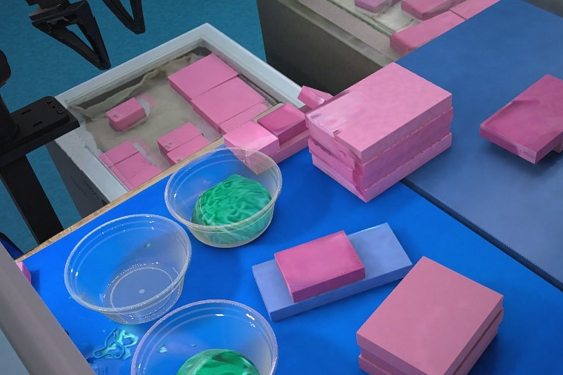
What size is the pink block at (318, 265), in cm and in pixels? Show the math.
Actual size ≈ 8.4 cm
Edge pixels: (283, 278), (356, 252)
Size in pixels = sqrt((356 - 283)^2 + (278 - 252)^2) = 77 px
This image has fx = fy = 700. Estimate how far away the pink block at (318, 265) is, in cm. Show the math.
Distance = focal length * actual size / size in pixels = 700 * 8.4 / 77 = 76.4 cm
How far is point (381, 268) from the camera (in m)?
0.762
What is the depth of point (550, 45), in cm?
104.8
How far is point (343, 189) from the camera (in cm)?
87.9
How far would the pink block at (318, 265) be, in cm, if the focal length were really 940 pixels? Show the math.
Distance = focal length * actual size / size in pixels = 940 * 8.4 / 77 = 102.5 cm
